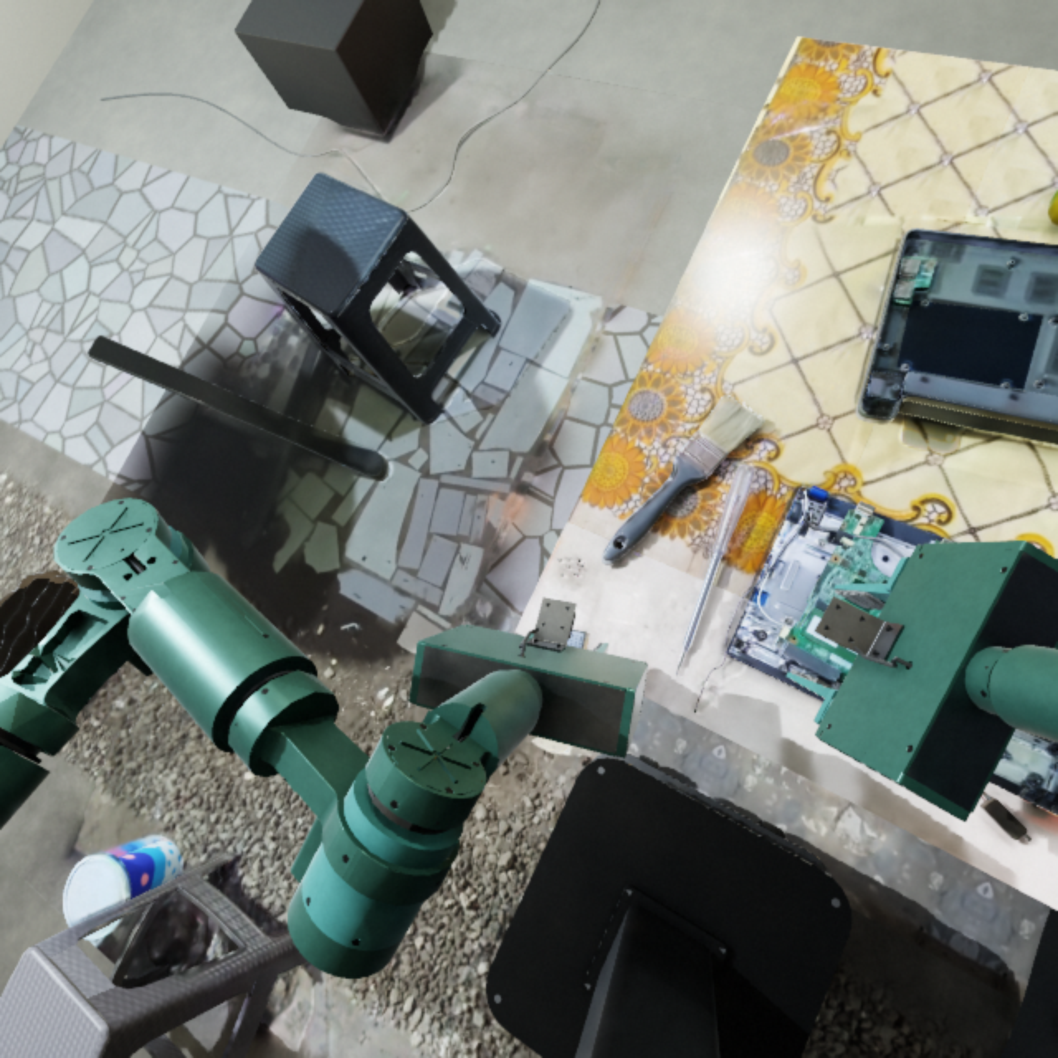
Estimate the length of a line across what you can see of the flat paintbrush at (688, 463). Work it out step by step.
Actual size ≈ 19.5 cm
Edges: (605, 547), (746, 406)
Size in the image = √((746 − 605)² + (547 − 406)²) = 199 px
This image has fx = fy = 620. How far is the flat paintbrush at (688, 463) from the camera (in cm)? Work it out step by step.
Distance from the camera = focal length × actual size / size in the image = 620 × 19.5 / 199 = 60.8 cm
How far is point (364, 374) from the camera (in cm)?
166.6
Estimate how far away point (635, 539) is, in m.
0.60
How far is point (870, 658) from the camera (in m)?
0.39
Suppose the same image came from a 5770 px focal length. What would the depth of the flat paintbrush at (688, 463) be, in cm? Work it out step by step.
Distance from the camera = focal length × actual size / size in the image = 5770 × 19.5 / 199 = 565.4 cm
